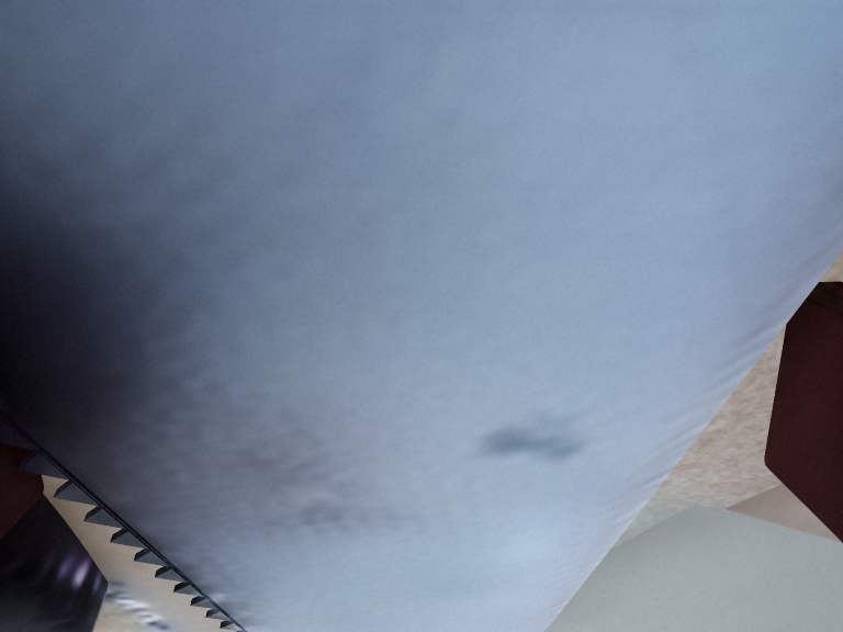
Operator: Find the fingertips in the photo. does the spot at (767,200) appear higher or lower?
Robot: higher
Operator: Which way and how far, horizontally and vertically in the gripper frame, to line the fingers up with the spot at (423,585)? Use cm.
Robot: 0.3 cm to the right; 4.4 cm down
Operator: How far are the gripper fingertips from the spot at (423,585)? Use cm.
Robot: 4.7 cm
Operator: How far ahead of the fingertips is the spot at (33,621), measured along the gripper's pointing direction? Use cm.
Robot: 2.8 cm
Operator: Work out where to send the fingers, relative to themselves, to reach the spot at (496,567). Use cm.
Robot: 1.5 cm to the right; 3.7 cm down; 1.3 cm forward
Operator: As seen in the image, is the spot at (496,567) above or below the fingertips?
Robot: below
